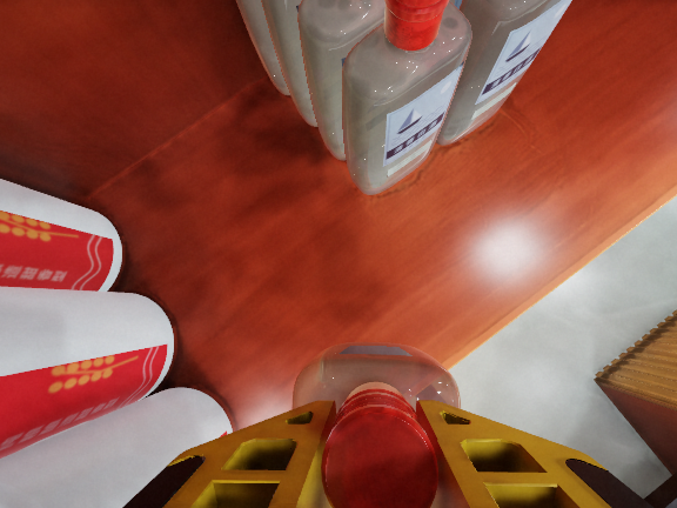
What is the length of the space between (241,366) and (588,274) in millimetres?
1383

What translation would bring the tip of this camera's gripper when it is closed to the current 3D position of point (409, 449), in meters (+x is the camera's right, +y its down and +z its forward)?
(0.003, -0.006, -0.026)

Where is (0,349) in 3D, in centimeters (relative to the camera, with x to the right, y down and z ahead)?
(-12.6, 3.6, 12.8)

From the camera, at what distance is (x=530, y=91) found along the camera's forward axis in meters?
0.245

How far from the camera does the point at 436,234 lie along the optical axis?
0.234 m

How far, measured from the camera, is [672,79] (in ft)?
0.777

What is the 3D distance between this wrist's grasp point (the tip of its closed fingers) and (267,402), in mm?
162

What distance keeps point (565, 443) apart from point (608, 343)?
383 mm

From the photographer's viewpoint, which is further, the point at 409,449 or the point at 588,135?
the point at 588,135

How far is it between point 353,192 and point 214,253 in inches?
4.40

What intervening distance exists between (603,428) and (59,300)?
1532 mm

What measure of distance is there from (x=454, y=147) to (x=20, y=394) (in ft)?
0.892

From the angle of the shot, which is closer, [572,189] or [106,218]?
[572,189]

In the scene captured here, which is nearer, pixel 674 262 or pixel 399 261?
pixel 399 261

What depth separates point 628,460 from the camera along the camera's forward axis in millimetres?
1089

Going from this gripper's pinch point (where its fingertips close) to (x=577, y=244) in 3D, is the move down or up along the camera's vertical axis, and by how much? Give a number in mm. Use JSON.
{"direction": "up", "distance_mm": 51}

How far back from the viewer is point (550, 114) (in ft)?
0.790

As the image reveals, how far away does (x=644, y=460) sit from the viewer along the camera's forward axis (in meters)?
1.085

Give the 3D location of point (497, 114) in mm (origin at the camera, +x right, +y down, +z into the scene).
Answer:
(120, -105, 244)

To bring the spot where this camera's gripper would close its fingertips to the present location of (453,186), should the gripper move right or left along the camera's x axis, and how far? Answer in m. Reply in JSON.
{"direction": "right", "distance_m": 0.074}

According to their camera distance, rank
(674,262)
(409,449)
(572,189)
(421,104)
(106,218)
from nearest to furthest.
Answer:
1. (409,449)
2. (421,104)
3. (572,189)
4. (106,218)
5. (674,262)

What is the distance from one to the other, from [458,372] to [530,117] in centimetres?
111.7

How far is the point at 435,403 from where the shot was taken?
3.13 inches

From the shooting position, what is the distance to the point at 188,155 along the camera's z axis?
0.260 m

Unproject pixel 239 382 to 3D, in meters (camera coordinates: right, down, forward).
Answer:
(-0.068, 0.089, 0.231)

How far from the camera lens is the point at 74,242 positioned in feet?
0.684

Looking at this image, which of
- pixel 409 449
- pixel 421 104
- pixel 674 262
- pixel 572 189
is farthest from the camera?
pixel 674 262
